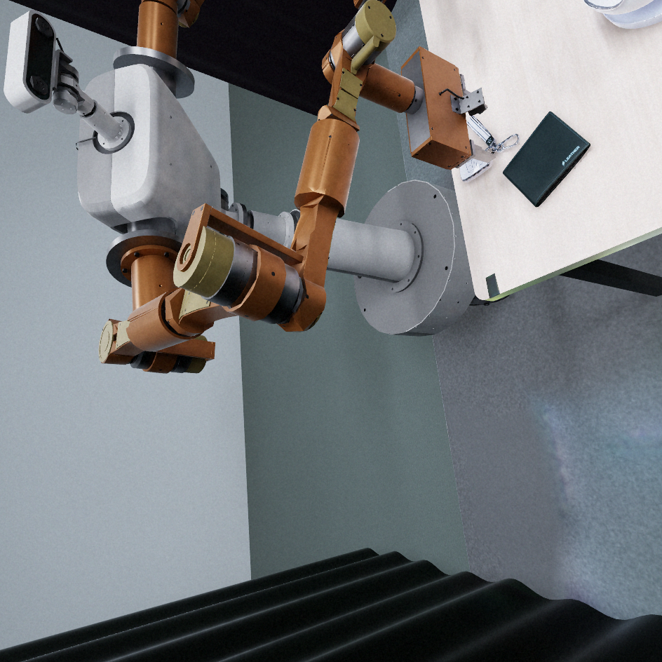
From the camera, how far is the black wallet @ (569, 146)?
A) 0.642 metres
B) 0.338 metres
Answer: A)
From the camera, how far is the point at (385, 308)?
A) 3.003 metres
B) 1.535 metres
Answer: B)
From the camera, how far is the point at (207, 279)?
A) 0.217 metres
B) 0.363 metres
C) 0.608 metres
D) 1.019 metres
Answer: B)
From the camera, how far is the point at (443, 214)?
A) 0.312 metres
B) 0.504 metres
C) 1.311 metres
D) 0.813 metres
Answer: C)
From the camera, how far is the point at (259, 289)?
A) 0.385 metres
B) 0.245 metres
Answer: A)
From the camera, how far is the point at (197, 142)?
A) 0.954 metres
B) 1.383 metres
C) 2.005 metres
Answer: A)
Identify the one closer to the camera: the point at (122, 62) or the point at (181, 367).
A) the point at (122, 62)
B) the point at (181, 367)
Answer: B)
